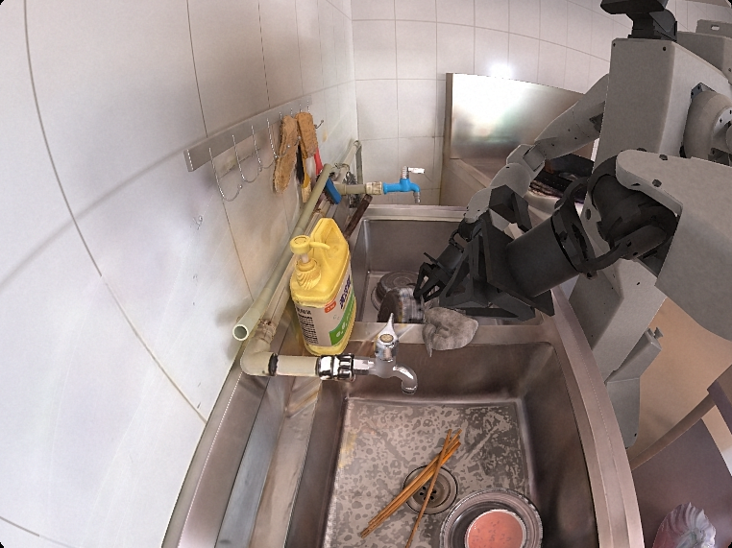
The range from the camera to the silver tap at (374, 364) is 35 cm.
The tap lever at (386, 343) lies at roughly 33 cm from the camera.
Depth-wise, of the spot at pixel (290, 428) and the spot at pixel (47, 393), the nearer is the spot at pixel (47, 393).
The distance of the spot at pixel (47, 393) from the spot at pixel (599, 413) is about 69 cm.
Of the spot at pixel (599, 413) and the spot at pixel (582, 321), the camera is farther from the spot at pixel (582, 321).
For the spot at pixel (571, 523) versus the spot at pixel (542, 493), the deeper object is the spot at pixel (542, 493).
The distance between the lens and the brown scrubber at (286, 168) is 51 cm.
